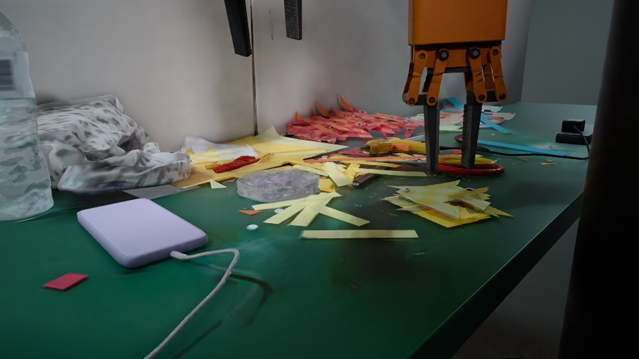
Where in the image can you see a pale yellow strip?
(309, 233)

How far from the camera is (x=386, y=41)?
1118mm

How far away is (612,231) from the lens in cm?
32.1

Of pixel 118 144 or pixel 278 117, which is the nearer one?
pixel 118 144

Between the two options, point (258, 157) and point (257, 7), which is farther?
point (257, 7)

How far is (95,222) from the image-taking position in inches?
15.11

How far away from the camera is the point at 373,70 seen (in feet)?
3.62

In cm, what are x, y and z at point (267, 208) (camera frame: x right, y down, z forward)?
(-5.7, 3.1, 44.4)

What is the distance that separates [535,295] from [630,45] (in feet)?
5.21

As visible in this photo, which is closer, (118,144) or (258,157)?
(118,144)

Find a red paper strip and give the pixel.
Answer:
(65,280)

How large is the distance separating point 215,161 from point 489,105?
1309 mm

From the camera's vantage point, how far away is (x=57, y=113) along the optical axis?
0.55 meters

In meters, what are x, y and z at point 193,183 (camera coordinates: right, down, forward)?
(-0.166, 0.005, 0.533)

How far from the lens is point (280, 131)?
914 mm

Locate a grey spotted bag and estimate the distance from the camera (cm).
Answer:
(77, 147), 47.1 cm

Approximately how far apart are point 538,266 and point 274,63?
163.3 cm

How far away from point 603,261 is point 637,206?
0.06m

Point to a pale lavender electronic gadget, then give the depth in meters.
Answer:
(140, 235), 0.351 meters

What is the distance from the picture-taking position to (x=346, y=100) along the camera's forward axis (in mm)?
1047

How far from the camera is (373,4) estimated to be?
1.05 metres
